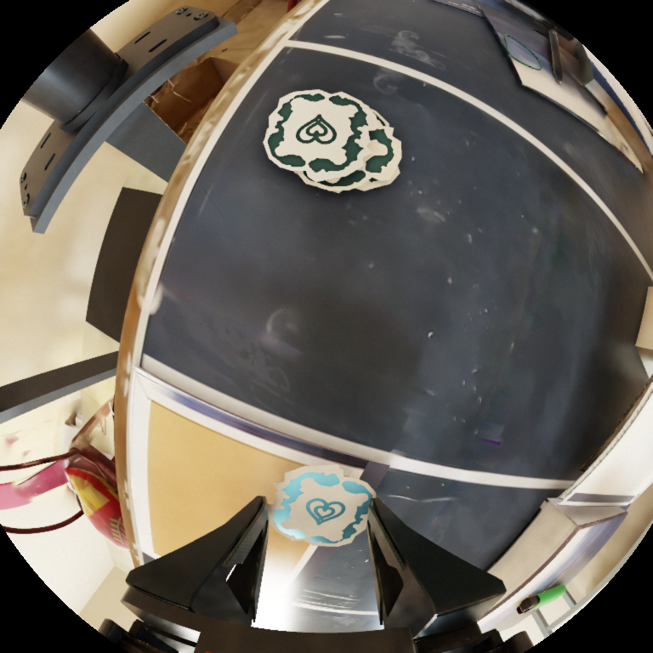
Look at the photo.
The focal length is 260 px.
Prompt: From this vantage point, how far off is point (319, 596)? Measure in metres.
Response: The camera is 0.146 metres from point (319, 596).

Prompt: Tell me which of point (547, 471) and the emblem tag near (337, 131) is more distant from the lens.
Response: It's point (547, 471).

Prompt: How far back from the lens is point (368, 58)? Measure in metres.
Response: Roughly 0.101 metres from the viewpoint.

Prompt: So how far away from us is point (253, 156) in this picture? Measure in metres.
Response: Point (253, 156) sits about 0.111 metres away.

